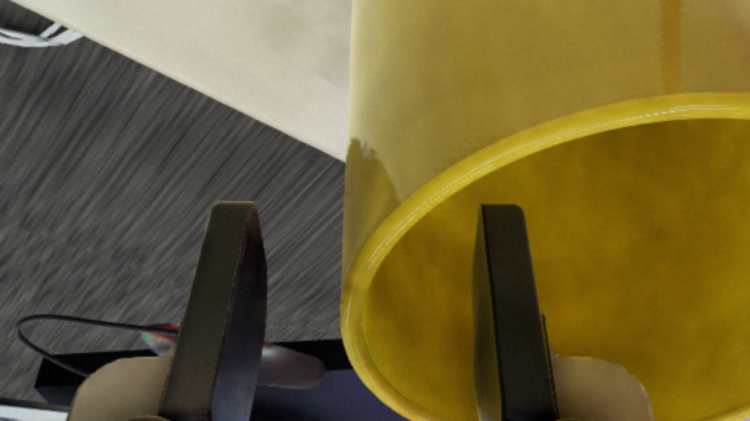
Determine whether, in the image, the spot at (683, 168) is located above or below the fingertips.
Above.
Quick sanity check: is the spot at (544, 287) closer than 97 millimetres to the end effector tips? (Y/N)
Y.
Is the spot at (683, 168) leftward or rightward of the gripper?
right
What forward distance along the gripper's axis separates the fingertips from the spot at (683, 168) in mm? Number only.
38
